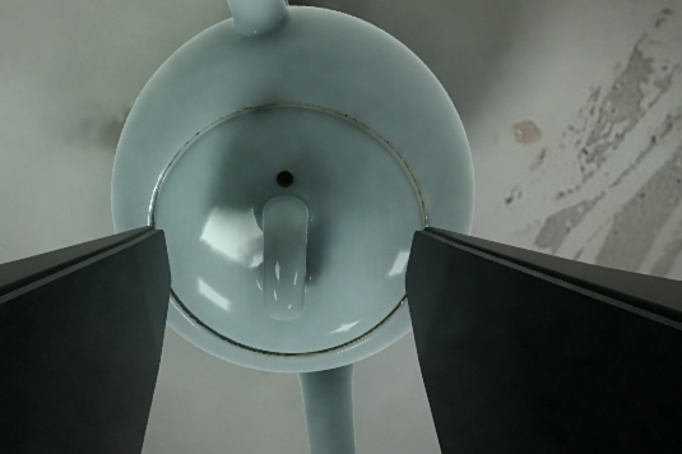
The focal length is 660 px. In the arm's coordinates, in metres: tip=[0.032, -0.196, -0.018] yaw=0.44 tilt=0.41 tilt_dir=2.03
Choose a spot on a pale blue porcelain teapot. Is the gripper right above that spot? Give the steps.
Pale blue porcelain teapot: pixel (293, 46)
Spot straight below the gripper: (288, 243)
Error right in the image ≈ 0.001 m
Error up in the image ≈ 0.026 m
Image right, in the arm's axes = (cos(yaw), sin(yaw)) = (cos(0.44), sin(0.44)) = (0.905, 0.426)
Image up, in the arm's axes = (-sin(yaw), cos(yaw)) = (-0.426, 0.905)
Move = error right · image right + error up · image up = 0.001 · (0.905, 0.426) + 0.026 · (-0.426, 0.905) = (-0.010, 0.024) m
New position = tip + move = (0.032, -0.196) + (-0.010, 0.024) = (0.022, -0.172) m
Length of the move = √((-0.010)² + 0.024²) = 0.026 m
Lined up (within 0.02 m)? 0.026 ≥ 0.02, so no
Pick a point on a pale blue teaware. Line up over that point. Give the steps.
Pale blue teaware: pixel (319, 251)
Spot straight below the gripper: (288, 243)
Error right in the image ≈ 0.005 m
Error up in the image ≈ -0.006 m
Image right, in the arm's axes = (cos(yaw), sin(yaw)) = (cos(0.44), sin(0.44)) = (0.905, 0.426)
Image up, in the arm's axes = (-sin(yaw), cos(yaw)) = (-0.426, 0.905)
Move = error right · image right + error up · image up = 0.005 · (0.905, 0.426) + (-0.006) · (-0.426, 0.905) = (0.007, -0.003) m
New position = tip + move = (0.032, -0.196) + (0.007, -0.003) = (0.039, -0.199) m
Length of the move = √(0.007² + (-0.003)²) = 0.008 m
Lined up before moving (within 0.02 m)? 0.008 < 0.02, so yes
